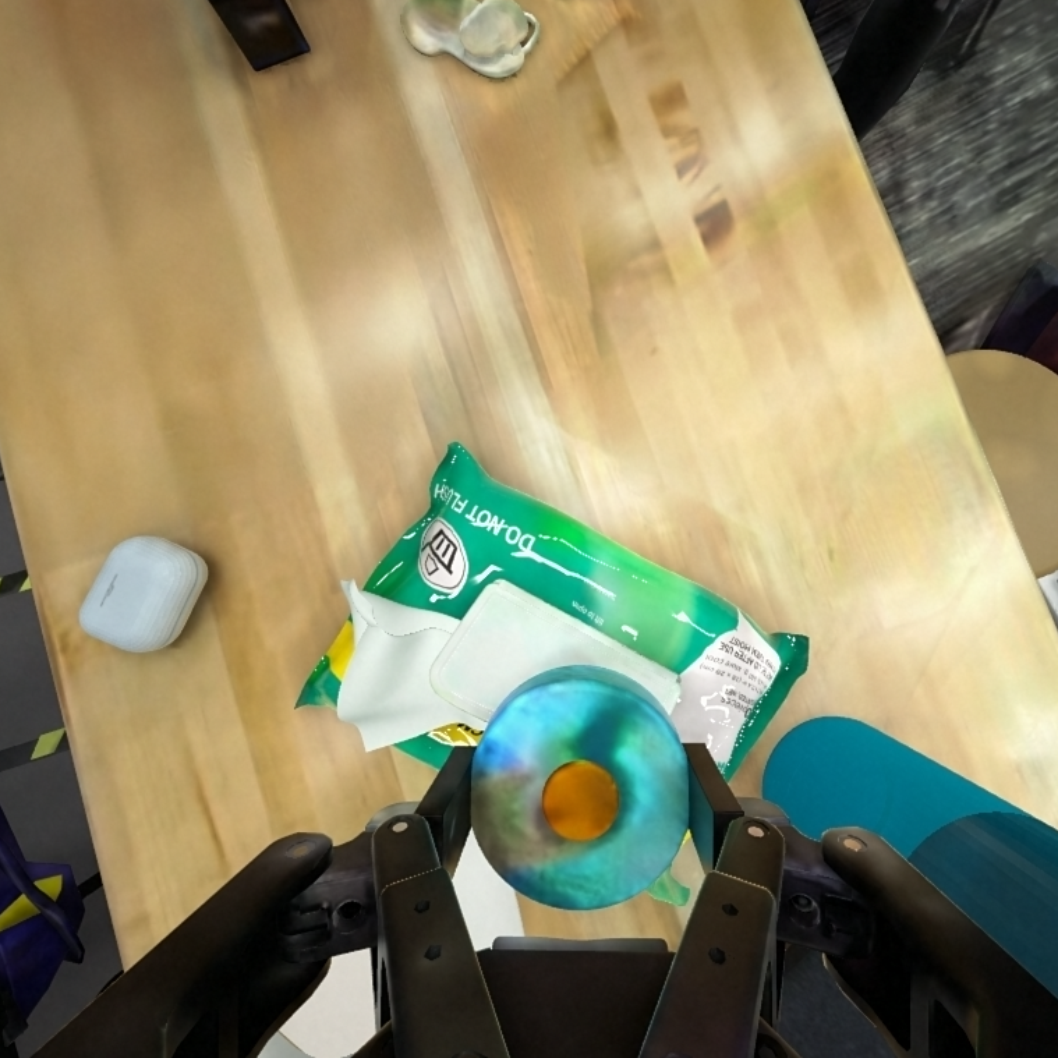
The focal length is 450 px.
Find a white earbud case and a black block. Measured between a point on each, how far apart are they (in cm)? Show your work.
White earbud case: pixel (149, 568), depth ≈ 24.9 cm
Black block: pixel (273, 41), depth ≈ 29.7 cm
Gap in the image plane ≈ 34.2 cm
Depth gap = 29.7 - 24.9 = 4.8 cm
Total distance = √(gap in the image plane² + depth gap²) = √(34.2² + 4.8²) = 34.5 cm
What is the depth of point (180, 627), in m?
0.266
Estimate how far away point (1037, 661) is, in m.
0.288
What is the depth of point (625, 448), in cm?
29.3
